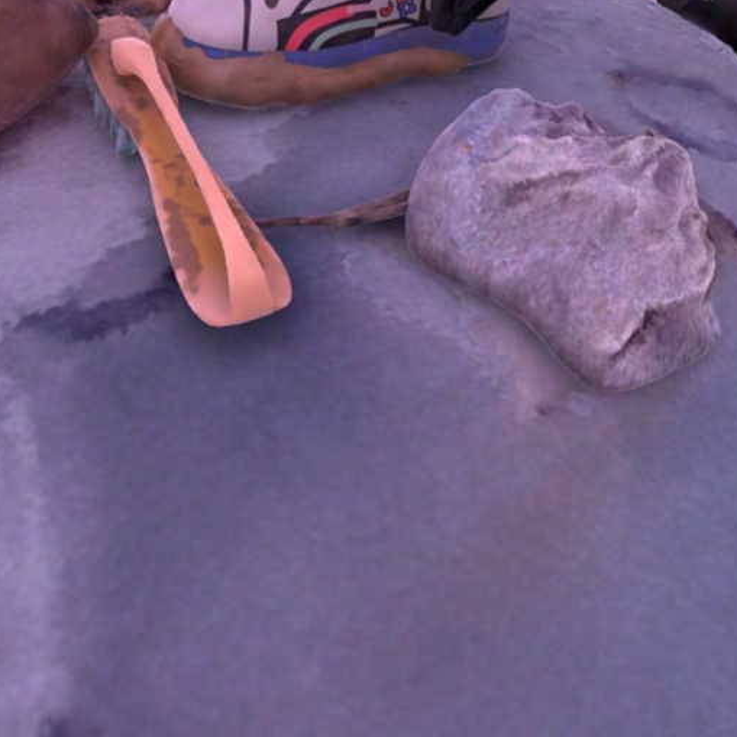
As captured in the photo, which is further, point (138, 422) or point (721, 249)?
point (721, 249)

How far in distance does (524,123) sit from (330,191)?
0.242 feet

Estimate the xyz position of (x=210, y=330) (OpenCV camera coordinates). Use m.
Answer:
(-0.045, -0.010, 0.212)

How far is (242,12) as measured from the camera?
0.877 feet

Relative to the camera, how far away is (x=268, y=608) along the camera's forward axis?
161 millimetres

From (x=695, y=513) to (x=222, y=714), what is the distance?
125mm

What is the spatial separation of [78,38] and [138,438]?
0.169 metres

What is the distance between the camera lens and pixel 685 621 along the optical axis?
16.1cm

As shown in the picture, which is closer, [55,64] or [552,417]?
[552,417]

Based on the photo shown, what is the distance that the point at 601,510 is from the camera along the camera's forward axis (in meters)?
0.182

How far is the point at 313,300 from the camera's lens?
223 millimetres

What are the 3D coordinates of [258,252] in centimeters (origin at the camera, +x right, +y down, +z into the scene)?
(-3.1, -3.1, 20.7)

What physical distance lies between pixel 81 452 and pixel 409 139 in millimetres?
175

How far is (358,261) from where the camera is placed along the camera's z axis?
9.29 inches

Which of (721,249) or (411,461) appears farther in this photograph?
(721,249)

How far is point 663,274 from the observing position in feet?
0.668

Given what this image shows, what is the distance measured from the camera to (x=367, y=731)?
0.473 ft
